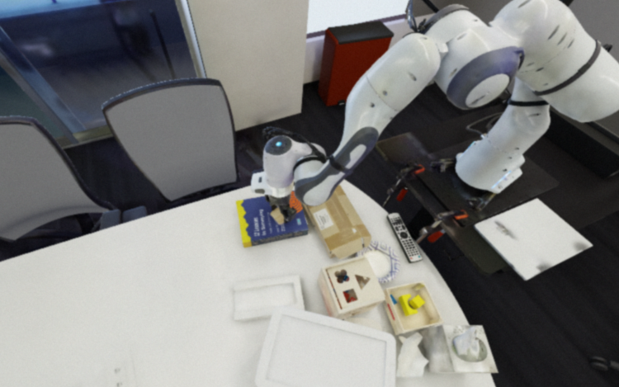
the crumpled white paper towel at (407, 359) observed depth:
69 cm.
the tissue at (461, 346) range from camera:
63 cm.
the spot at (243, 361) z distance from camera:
69 cm.
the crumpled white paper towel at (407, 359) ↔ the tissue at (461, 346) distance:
14 cm.
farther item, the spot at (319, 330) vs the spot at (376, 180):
The spot at (376, 180).
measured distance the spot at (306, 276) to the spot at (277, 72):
182 cm.
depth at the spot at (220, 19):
172 cm.
